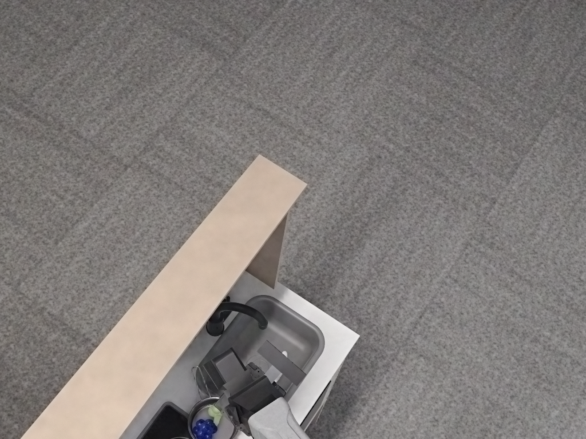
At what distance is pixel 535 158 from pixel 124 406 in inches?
77.65

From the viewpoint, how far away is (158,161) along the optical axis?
2.696 m

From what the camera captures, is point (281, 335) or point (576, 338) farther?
point (576, 338)

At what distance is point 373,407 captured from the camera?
2392mm

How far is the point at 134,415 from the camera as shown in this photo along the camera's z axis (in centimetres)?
121.5

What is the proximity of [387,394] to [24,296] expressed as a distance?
3.504 feet

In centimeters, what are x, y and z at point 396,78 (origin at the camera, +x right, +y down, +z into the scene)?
(35.2, -48.1, 293.1)

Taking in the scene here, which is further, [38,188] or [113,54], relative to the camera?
[113,54]

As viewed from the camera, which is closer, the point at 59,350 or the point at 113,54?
the point at 59,350

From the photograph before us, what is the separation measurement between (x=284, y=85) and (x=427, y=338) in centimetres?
97.6

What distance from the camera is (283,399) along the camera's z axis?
4.264 feet

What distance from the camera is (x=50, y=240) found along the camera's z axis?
99.95 inches

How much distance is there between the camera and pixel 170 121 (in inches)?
109.02

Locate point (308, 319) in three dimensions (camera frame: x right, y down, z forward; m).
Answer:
(0.031, 0.206, 1.769)

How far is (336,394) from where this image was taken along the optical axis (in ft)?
7.876

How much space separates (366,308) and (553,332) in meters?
0.559

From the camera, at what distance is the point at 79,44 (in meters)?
2.877
